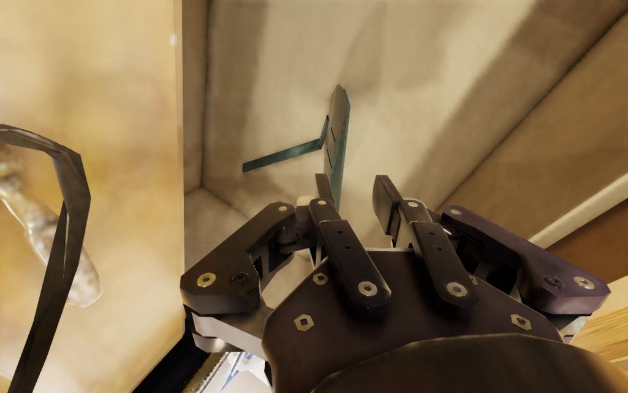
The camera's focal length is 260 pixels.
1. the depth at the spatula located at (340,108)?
roughly 27.3 cm
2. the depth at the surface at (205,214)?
roughly 53.5 cm
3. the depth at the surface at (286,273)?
roughly 50.2 cm
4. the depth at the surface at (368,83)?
roughly 31.2 cm
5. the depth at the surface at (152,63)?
roughly 12.0 cm
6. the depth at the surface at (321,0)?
roughly 29.1 cm
